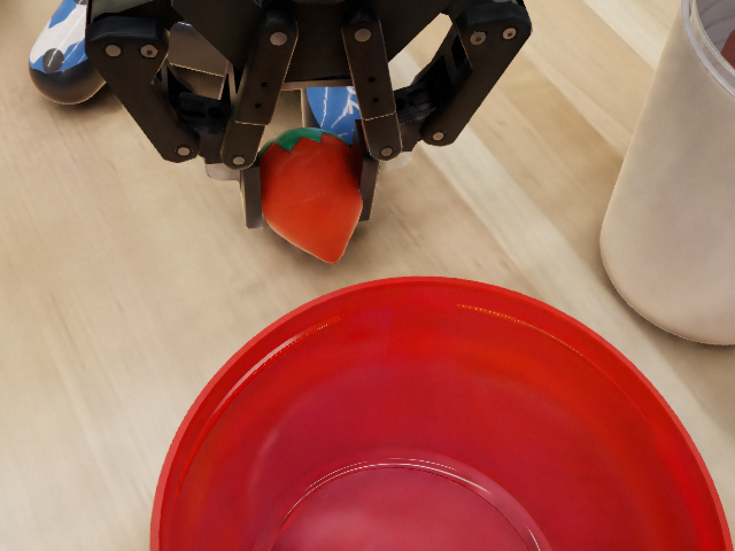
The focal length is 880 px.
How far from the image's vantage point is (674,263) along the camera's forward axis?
30.6 cm

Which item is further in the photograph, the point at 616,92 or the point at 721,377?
the point at 616,92

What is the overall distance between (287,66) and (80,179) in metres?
0.135

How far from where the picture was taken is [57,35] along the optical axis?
368 millimetres

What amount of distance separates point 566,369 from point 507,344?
19 millimetres

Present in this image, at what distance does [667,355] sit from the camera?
335 mm

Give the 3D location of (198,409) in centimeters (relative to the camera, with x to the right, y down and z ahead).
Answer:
(-4.2, 3.3, 22.0)

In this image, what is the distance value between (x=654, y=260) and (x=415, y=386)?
0.332 feet

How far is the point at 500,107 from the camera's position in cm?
40.6

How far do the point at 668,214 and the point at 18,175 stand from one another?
0.253 meters

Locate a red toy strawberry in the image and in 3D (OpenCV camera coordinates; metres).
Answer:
(300, 187), at (-0.024, -0.032, 0.318)

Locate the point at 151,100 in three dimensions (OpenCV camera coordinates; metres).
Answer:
(-0.067, -0.054, 0.274)

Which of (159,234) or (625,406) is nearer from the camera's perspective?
(625,406)

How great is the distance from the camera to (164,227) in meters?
0.351

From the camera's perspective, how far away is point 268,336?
234 mm

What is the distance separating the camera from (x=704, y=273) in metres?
0.300

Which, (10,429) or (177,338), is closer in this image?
(10,429)

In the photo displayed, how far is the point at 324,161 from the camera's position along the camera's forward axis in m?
0.320
